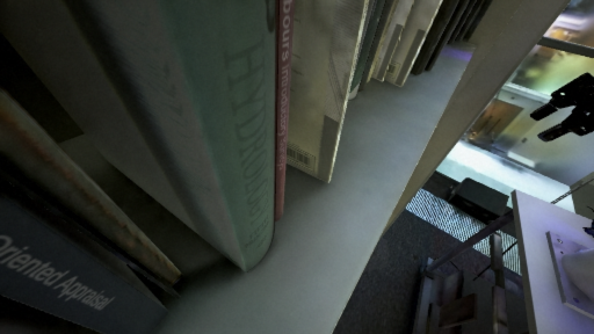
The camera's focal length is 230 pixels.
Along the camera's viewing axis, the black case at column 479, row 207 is 1675 millimetres out.
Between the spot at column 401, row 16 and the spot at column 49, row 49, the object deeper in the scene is the spot at column 401, row 16.
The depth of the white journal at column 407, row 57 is 389 millimetres.
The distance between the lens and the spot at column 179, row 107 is 63 millimetres.
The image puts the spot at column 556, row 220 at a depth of 815 millimetres.
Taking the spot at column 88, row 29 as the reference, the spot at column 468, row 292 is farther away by 1034 millimetres.
